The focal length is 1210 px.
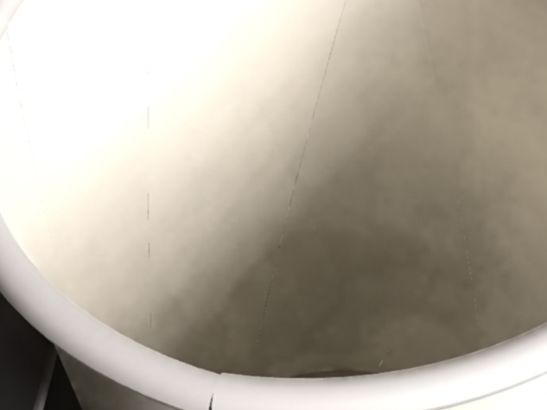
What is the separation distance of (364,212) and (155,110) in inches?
1.38

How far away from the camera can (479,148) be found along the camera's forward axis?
0.481 feet

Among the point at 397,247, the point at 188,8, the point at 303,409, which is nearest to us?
the point at 303,409

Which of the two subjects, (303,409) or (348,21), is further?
(348,21)

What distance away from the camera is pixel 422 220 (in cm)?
16.0

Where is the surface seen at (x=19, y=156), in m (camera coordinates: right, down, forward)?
(-0.025, -0.005, 0.118)

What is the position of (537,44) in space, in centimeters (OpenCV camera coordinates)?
(2.9, -1.8, 13.0)

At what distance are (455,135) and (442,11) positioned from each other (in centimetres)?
1.7

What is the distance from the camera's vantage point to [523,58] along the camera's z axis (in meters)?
0.134

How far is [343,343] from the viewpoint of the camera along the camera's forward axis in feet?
0.589

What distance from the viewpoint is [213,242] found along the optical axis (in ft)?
0.527

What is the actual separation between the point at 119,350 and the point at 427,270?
0.282 feet

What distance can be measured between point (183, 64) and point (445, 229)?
42mm

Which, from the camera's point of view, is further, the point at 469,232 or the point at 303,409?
the point at 469,232

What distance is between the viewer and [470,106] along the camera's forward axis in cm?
14.4

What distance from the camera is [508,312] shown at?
0.514 ft

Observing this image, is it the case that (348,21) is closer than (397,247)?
Yes

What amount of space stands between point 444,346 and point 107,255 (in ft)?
0.179

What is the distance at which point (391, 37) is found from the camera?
144mm

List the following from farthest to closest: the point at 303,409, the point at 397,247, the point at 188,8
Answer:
1. the point at 397,247
2. the point at 188,8
3. the point at 303,409

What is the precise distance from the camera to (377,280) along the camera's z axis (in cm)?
17.0

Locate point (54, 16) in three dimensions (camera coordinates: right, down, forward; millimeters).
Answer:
(-22, -19, 124)
